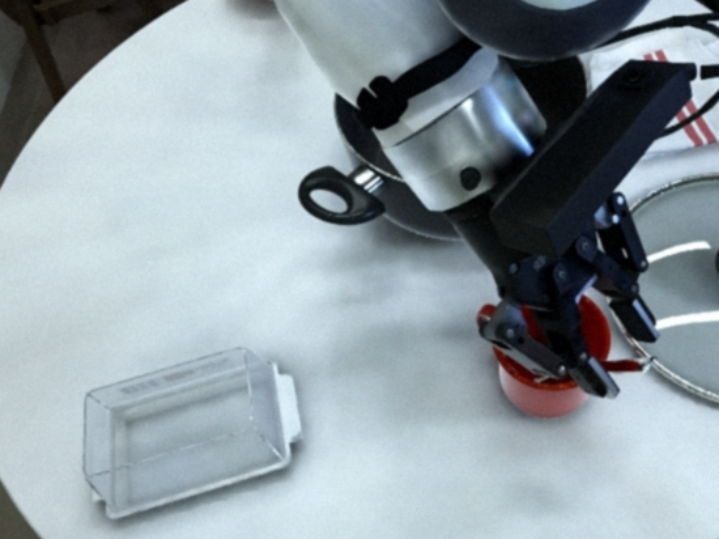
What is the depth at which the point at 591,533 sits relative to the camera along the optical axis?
0.525 m

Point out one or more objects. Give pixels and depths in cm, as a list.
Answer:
- clear dish cover (209,415): 55.1 cm
- clear butter dish (285,408): 60.6 cm

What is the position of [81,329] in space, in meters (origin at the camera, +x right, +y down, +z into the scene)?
(-0.275, 0.059, 0.715)

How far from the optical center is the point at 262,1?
958 mm

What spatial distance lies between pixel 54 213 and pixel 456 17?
2.140ft

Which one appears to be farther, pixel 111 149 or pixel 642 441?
pixel 111 149

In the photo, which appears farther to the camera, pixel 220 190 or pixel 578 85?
pixel 220 190

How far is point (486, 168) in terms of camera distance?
14.52 inches

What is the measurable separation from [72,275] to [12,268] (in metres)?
0.073

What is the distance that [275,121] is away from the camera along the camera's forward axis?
827 mm

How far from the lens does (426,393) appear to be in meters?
0.610

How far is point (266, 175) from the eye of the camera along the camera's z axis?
78.2 centimetres

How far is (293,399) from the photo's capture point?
0.609 meters

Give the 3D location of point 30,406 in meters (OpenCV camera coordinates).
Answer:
(-0.306, 0.127, 0.678)

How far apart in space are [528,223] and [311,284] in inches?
15.80

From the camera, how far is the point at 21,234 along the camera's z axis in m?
0.799

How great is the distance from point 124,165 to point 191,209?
12.0 centimetres

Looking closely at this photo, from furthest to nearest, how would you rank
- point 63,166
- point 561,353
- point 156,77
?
point 156,77 > point 63,166 > point 561,353
